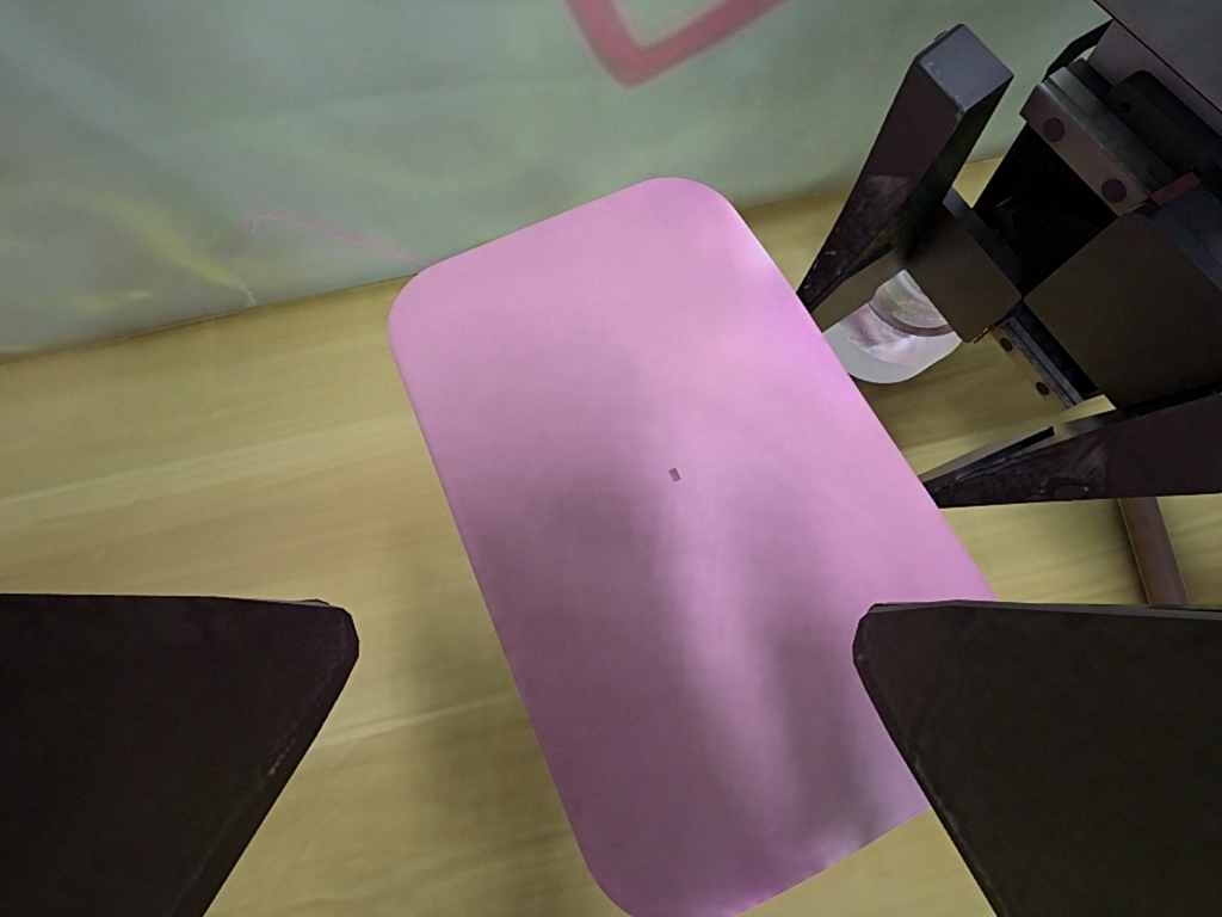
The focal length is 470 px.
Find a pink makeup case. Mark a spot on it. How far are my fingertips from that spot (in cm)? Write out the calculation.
Where the fingertips would meet: pixel (598, 598), depth ≈ 7.8 cm
Pink makeup case: pixel (754, 472), depth ≈ 12.9 cm
Ahead = object depth - fingertip depth = 12.9 - 7.8 = 5.1 cm
Right of the fingertips ≈ 4.1 cm
Down from the fingertips ≈ -1.9 cm
Distance = √(ahead² + right² + down²) = √(5.1² + 4.1² + (-1.9)²) = 6.8 cm
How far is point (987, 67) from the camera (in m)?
0.108
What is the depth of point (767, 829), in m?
0.107
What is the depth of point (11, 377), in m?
0.294
